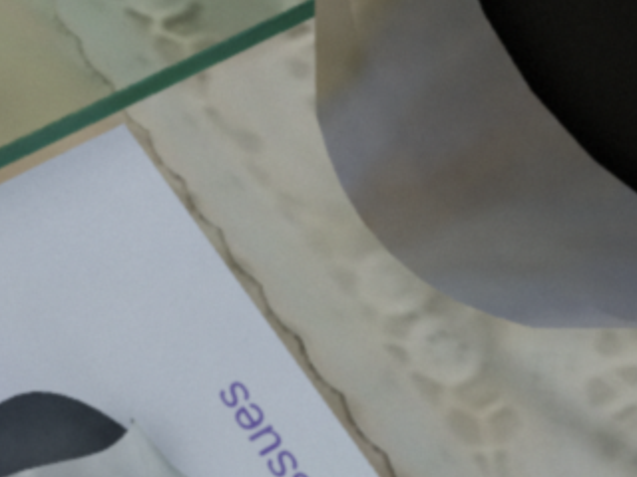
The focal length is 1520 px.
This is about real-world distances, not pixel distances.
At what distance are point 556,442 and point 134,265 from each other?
121 mm

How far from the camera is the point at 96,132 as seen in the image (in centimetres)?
40.2

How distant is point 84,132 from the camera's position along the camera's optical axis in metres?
0.402

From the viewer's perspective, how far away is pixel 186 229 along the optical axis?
0.315 m

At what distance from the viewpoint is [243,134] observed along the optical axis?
1.331ft

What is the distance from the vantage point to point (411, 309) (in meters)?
0.385

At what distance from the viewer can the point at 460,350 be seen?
38.0 cm

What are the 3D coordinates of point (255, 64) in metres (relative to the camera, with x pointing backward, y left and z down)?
(-0.418, 0.017, -0.048)

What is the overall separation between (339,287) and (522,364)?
0.161 feet

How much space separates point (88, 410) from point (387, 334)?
3.30 inches

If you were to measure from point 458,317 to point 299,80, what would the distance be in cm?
8.1

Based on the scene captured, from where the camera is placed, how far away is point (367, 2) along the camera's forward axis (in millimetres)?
24

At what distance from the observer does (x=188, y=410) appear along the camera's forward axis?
294 mm

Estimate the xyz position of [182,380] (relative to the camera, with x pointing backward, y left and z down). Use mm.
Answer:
(-297, 27, 28)

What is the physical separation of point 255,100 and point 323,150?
0.078 ft

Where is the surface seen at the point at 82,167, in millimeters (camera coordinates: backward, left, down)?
(-319, 50, -15)

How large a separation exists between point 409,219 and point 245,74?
387 millimetres

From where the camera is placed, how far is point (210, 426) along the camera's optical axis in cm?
29.3
